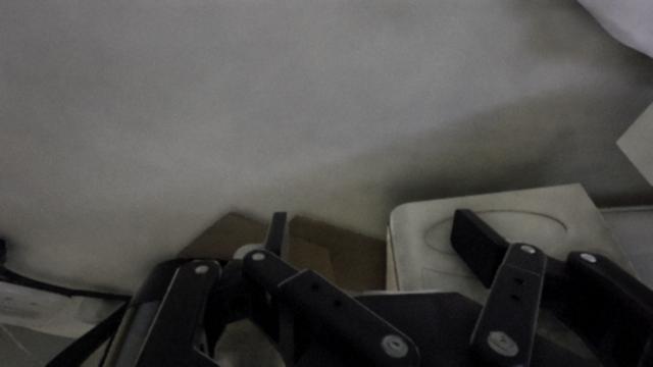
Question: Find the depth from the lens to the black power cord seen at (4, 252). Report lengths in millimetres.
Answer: 263

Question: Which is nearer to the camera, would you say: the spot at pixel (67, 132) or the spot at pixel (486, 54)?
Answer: spot at pixel (486, 54)

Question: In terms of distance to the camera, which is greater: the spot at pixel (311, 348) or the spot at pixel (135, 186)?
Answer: spot at pixel (135, 186)

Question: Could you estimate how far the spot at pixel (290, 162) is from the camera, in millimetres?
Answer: 188

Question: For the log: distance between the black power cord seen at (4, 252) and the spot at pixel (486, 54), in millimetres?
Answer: 387

